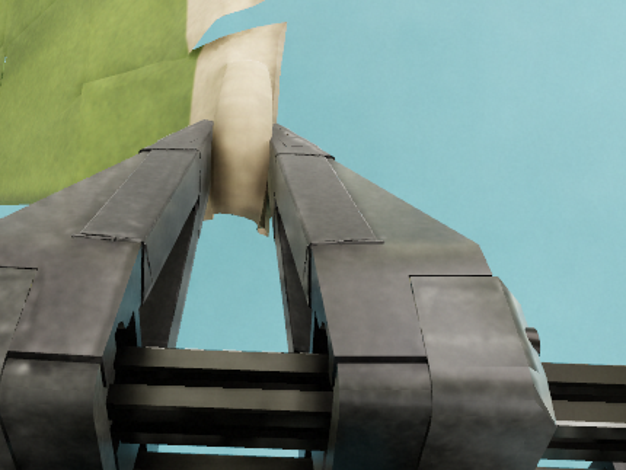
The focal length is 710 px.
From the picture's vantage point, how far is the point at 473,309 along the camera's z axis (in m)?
0.09

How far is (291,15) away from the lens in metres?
0.60

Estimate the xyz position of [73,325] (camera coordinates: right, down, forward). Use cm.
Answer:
(-2.9, 1.1, 8.3)

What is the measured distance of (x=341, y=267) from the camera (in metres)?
0.10

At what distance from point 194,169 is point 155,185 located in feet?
0.07

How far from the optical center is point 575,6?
0.47 m

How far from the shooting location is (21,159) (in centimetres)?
26.9

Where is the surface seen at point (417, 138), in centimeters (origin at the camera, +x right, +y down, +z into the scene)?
(7.1, -6.7, 50.8)

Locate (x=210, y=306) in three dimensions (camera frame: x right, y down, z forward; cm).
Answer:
(-8.4, 5.7, 56.2)

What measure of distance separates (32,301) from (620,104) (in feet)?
1.40

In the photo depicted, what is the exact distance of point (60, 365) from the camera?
0.08 metres

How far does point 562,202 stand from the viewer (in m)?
0.45

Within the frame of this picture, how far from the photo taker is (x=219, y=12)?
19.2 cm

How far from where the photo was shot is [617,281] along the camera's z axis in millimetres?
417
